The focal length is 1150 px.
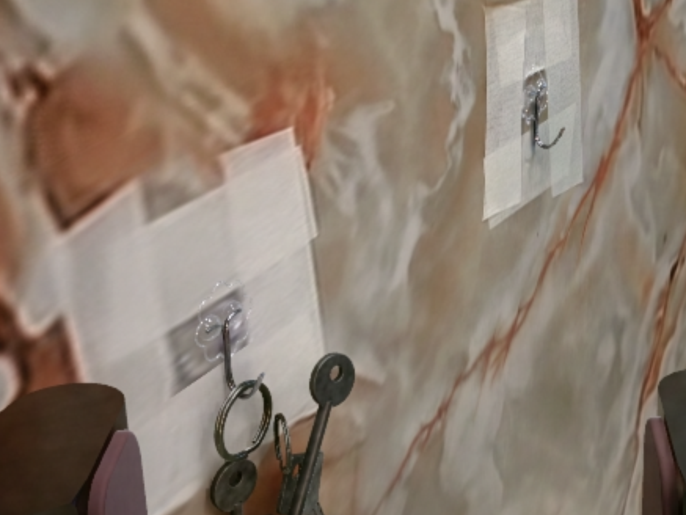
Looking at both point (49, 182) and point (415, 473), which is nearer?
point (49, 182)

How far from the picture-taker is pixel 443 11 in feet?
1.440

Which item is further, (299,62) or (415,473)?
(415,473)

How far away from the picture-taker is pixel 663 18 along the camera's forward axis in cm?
62.9

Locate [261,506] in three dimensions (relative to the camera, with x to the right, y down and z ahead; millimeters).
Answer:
(-28, 87, 405)

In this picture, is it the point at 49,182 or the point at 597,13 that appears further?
the point at 597,13

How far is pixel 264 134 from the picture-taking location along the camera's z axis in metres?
0.366

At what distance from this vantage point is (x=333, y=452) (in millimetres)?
437

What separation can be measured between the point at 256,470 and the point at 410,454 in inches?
4.63

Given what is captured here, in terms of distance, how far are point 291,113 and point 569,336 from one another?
285 millimetres

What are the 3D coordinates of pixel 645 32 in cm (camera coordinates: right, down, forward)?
(16.4, -12.2, 61.3)

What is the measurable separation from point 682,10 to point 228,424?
40.8cm

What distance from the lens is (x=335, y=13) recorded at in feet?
1.259

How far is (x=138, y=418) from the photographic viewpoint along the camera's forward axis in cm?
34.5

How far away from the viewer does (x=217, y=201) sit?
0.355m

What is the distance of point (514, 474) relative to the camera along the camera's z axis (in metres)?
0.582

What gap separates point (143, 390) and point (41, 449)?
0.154m
